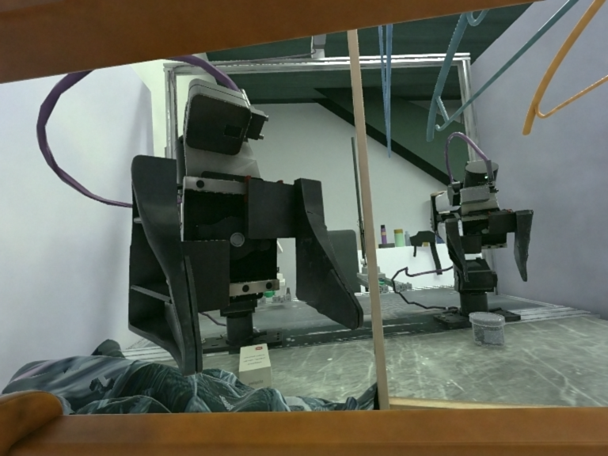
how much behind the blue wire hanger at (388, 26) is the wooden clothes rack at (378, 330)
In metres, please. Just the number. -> 0.095
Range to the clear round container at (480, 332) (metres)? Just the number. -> 0.498
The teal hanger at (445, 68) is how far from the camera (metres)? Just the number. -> 0.386
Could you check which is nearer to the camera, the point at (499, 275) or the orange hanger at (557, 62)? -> orange hanger at (557, 62)
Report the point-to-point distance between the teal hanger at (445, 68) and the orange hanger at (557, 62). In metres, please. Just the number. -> 0.160
